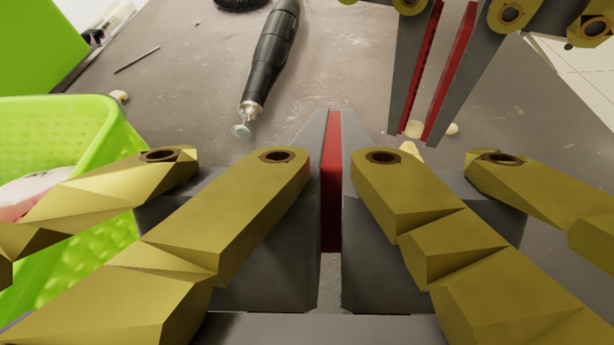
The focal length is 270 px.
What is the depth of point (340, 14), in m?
0.30
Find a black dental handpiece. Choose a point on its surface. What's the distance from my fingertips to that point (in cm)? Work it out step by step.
Where the fingertips would meet: at (334, 137), depth ≈ 10.9 cm
Black dental handpiece: at (285, 28), depth ≈ 22.5 cm
Forward = object depth − fingertip depth = 22.5 − 10.9 = 11.6 cm
Right of the fingertips ≈ -4.2 cm
Down from the fingertips ≈ -9.2 cm
Distance = √(forward² + right² + down²) = √(11.6² + (-4.2)² + (-9.2)²) = 15.4 cm
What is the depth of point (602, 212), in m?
0.03
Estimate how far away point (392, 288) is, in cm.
4.7
